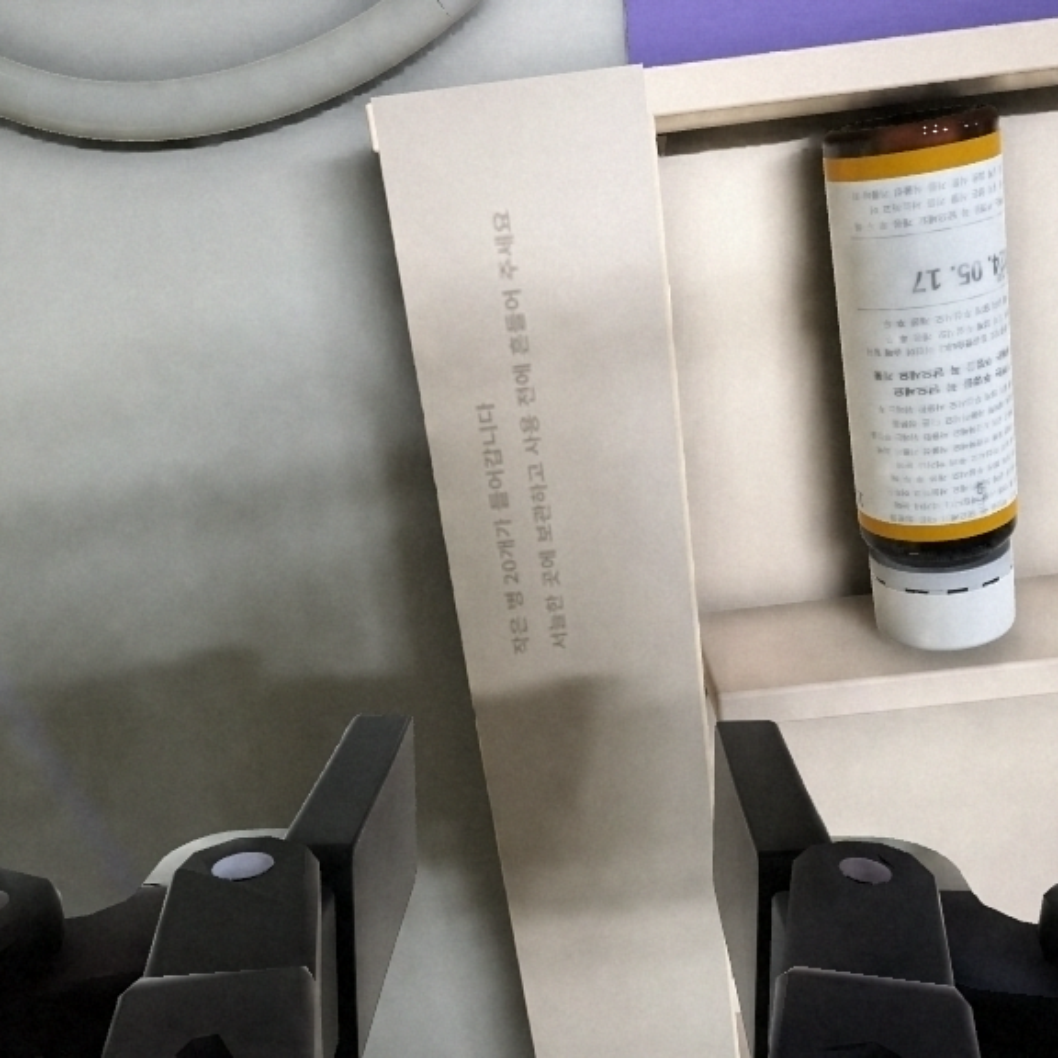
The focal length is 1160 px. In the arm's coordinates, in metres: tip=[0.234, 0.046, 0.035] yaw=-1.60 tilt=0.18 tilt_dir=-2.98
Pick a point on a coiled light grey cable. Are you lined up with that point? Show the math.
Coiled light grey cable: pixel (340, 52)
Spot straight below the gripper: (563, 656)
Gap right in the image ≈ -0.030 m
Gap up in the image ≈ 0.083 m
Image right, in the arm's axes = (cos(yaw), sin(yaw)) = (cos(-1.60), sin(-1.60)) = (-0.029, -1.000)
Image up, in the arm's axes = (-sin(yaw), cos(yaw)) = (1.000, -0.029)
Move = gap right * image right + gap up * image up = -0.030 * (-0.029, -1.000) + 0.083 * (1.000, -0.029) = (0.084, 0.028) m
Target = tip + move = (0.234, 0.046) + (0.084, 0.028) = (0.318, 0.074) m
Distance to move = sqrt(0.084^2 + 0.028^2) = 0.089 m
Lined up (within 0.02 m)? 0.089 >= 0.02, so no
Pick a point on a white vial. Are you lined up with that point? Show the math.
White vial: pixel (913, 386)
Spot straight below the gripper: (563, 656)
Gap right in the image ≈ 0.050 m
Gap up in the image ≈ 0.039 m
Image right, in the arm's axes = (cos(yaw), sin(yaw)) = (cos(-1.60), sin(-1.60)) = (-0.029, -1.000)
Image up, in the arm's axes = (-sin(yaw), cos(yaw)) = (1.000, -0.029)
Move = gap right * image right + gap up * image up = 0.050 * (-0.029, -1.000) + 0.039 * (1.000, -0.029) = (0.038, -0.051) m
Target = tip + move = (0.234, 0.046) + (0.038, -0.051) = (0.272, -0.005) m
Distance to move = sqrt(0.038^2 + (-0.051)^2) = 0.064 m
Lined up (within 0.02 m)? 0.064 >= 0.02, so no
